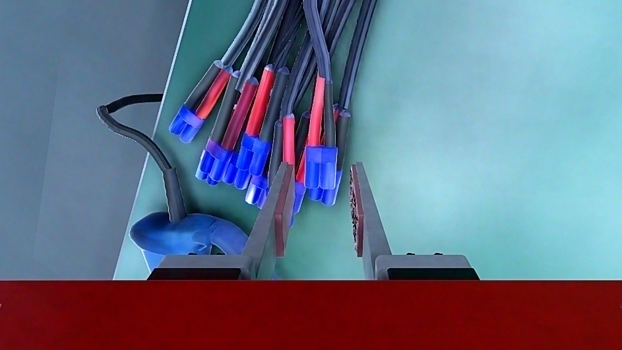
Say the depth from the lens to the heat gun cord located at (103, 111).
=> 0.280 metres
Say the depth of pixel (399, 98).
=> 0.216 metres
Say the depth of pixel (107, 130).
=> 1.316 metres
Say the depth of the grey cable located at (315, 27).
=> 0.204 metres
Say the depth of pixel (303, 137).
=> 0.237 metres
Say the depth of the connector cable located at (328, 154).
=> 0.223 metres
